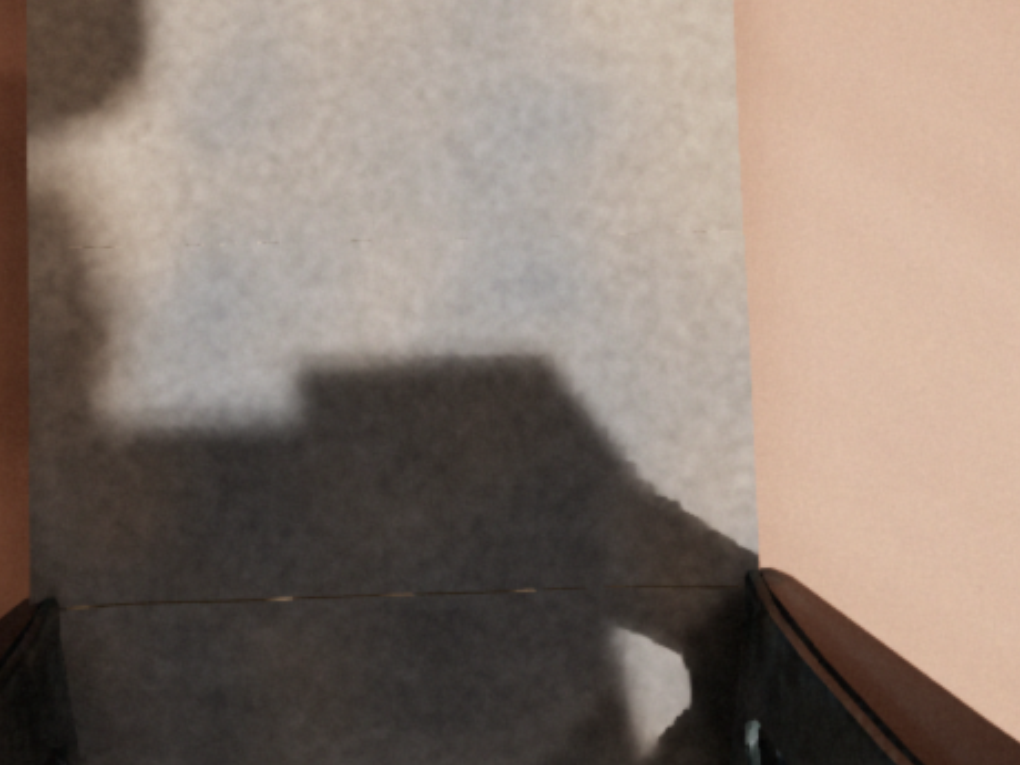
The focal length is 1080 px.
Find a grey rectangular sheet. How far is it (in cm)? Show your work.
Position in the image: (502, 353)
Edge pixels: (29, 333), (749, 328)
Size in pixels = √((749 - 29)² + (333 - 328)²) = 720 px
Physical size ≈ 6.2 cm
Distance from the camera = focal length · physical size / size in pixels = 1080 · 6.2 / 720 = 9.3 cm
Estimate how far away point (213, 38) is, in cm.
9.6
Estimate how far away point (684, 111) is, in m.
0.10
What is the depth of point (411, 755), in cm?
9.4
